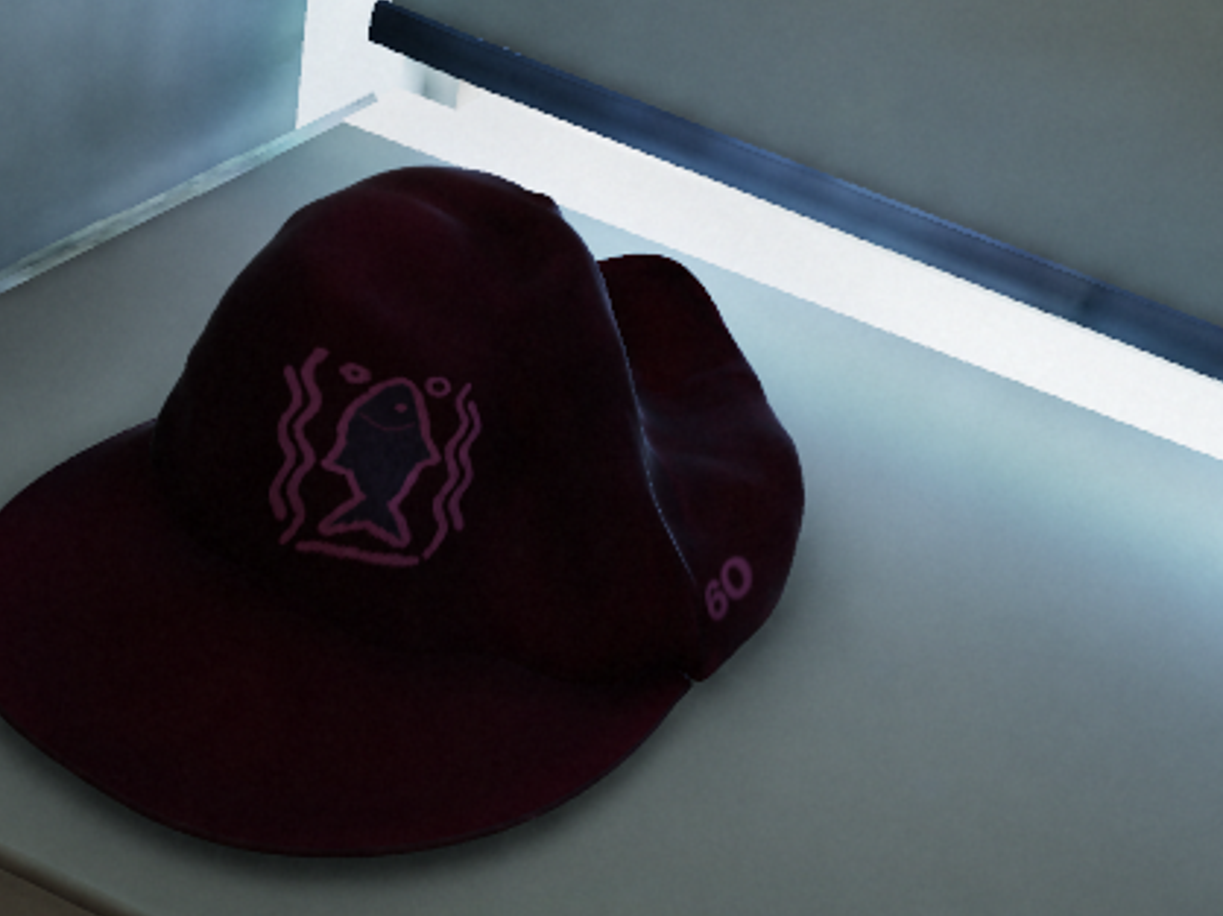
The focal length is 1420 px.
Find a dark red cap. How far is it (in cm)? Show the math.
Location: (399, 501)
Opposite edges: (196, 345), (620, 765)
Apparent span = √((620 − 196)² + (765 − 345)²) = 597 px
Real span ≈ 17.3 cm
Distance from the camera = focal length × real span / apparent span = 1420 × 17.3 / 597 = 41.1 cm
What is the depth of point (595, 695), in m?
0.402
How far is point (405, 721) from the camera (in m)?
0.370
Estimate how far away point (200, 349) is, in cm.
41.9
